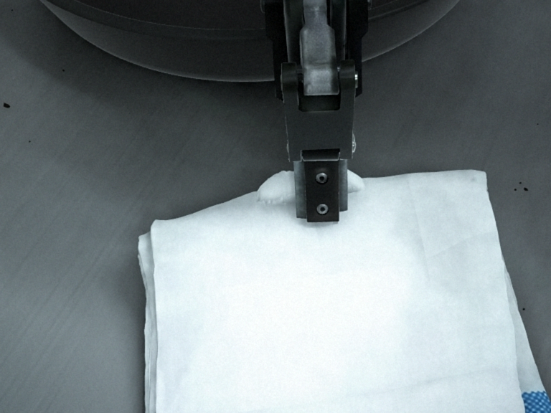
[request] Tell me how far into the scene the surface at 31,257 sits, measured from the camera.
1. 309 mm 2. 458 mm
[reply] 2
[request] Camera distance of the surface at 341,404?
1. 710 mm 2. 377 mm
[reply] 2
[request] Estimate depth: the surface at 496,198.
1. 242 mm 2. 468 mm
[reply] 2
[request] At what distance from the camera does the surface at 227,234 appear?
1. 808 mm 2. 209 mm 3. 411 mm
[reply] 3
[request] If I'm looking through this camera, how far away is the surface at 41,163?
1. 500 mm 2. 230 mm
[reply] 1
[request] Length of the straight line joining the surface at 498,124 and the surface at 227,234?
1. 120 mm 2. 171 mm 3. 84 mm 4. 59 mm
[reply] 2
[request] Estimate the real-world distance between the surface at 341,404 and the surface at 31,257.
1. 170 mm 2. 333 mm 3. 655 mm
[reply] 1
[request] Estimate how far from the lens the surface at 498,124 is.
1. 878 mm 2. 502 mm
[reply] 2
